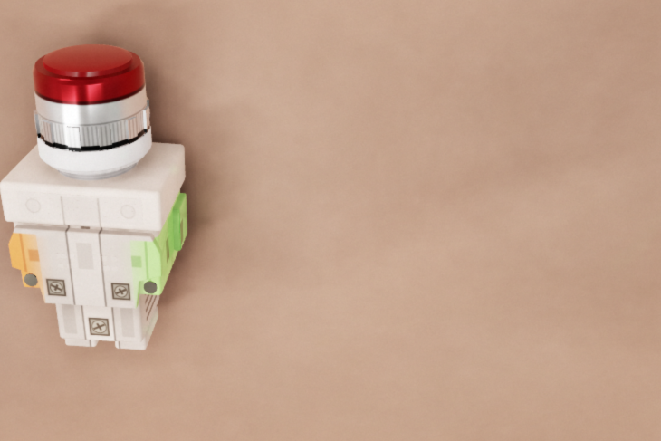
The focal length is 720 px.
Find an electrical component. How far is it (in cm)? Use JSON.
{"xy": [119, 201], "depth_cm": 17.0}
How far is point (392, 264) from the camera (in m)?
0.21
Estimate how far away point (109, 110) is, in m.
0.16
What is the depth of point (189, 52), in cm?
18.8
